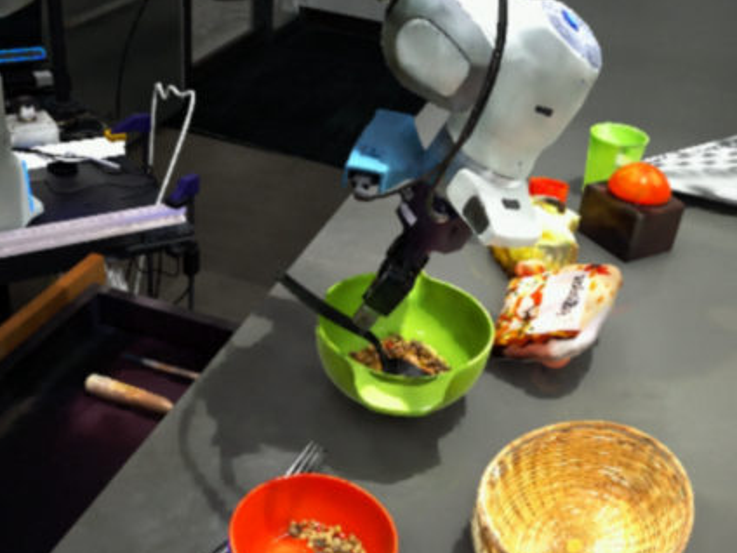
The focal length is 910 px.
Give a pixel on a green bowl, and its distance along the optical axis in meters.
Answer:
[445, 331], 1.030 meters

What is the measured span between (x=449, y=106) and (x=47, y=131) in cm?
98.1

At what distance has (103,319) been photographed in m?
1.238

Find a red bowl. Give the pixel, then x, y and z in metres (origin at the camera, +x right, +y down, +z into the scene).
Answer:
(339, 503), at (-0.025, 0.201, 0.802)

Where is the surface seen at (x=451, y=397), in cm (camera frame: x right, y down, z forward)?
(8.3, 12.1, 90.9)

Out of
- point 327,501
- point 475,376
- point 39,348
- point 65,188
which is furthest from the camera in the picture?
point 65,188

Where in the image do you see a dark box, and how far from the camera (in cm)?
(645, 213), 125.0 cm

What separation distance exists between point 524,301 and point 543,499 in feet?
0.975

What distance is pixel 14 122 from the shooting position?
1.534 m

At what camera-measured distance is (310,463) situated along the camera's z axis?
867mm

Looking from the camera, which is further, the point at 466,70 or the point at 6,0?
the point at 6,0

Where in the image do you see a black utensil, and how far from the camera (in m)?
(303,294), 0.944 m

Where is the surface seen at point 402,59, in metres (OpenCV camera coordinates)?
(0.029, -0.182, 0.771)

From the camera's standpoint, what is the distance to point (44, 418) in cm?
107.4

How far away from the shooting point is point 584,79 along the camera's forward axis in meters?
0.739

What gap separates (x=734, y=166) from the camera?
61.35 inches

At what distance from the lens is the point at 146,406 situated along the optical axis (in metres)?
1.086

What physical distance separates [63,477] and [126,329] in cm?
27.9

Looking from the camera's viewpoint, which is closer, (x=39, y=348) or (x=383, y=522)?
(x=383, y=522)

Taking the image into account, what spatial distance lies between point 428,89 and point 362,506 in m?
0.362

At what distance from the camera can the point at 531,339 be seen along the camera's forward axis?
100.8 cm
